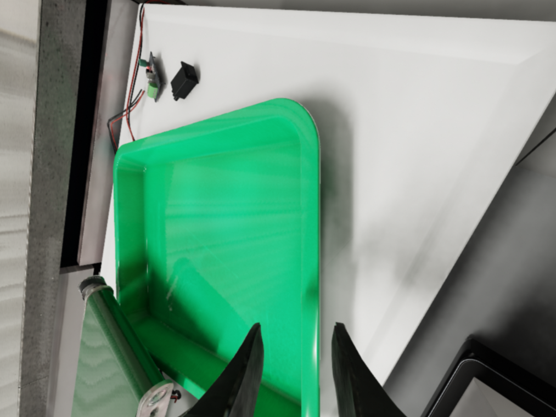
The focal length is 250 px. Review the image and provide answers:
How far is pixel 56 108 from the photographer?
0.355 m

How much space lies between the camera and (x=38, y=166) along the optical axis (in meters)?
0.370

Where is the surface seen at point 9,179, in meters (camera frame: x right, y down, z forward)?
(-0.465, -0.051, 0.499)

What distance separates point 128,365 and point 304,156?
0.257 m

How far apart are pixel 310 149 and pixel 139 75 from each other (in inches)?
13.62

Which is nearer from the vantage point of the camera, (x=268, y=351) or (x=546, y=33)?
(x=546, y=33)

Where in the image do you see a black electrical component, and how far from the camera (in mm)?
[183, 82], 277 mm

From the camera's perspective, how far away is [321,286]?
186mm

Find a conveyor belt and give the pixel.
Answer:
(152, 408)

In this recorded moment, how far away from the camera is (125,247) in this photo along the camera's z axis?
0.357 meters

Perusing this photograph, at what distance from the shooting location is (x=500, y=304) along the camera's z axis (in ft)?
2.127

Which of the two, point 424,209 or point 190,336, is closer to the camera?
point 424,209

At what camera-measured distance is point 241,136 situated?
0.679ft

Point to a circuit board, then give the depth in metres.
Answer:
(153, 79), 0.334 metres

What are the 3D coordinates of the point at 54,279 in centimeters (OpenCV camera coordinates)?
(-35.3, 11.3, 44.8)

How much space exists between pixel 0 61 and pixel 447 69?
2.509 ft

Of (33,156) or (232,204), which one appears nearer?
(232,204)

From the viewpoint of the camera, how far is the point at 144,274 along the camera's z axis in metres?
0.369

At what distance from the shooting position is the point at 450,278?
28.75 inches

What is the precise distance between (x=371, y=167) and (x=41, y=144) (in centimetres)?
42.1
